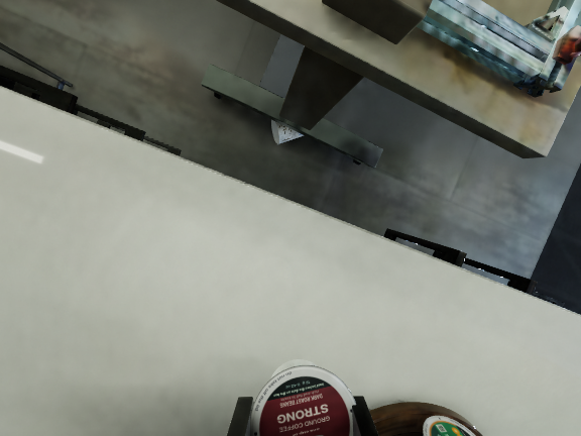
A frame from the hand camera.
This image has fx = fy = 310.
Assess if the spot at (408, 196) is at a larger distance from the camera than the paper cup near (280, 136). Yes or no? Yes.
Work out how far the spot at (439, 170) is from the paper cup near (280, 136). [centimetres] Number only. 62.3
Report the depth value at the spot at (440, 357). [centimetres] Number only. 28.3
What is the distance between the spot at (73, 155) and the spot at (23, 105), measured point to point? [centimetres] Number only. 4.6
